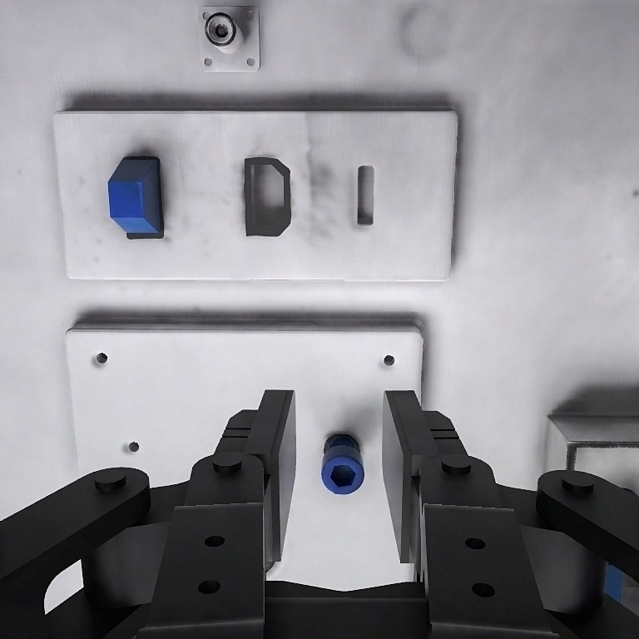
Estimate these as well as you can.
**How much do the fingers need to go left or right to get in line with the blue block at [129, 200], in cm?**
Looks like 5.7 cm to the left.

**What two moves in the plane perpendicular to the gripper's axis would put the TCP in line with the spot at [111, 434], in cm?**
Move 7.3 cm to the left and 2.5 cm down.

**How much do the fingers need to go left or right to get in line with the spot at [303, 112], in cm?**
Looks like 1.0 cm to the left.

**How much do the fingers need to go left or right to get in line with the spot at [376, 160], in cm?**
Looks like 1.1 cm to the right.

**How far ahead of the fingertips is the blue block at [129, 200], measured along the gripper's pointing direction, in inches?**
About 1.7 in along the axis.

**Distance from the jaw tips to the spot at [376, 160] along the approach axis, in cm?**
The spot at [376, 160]: 5.8 cm.

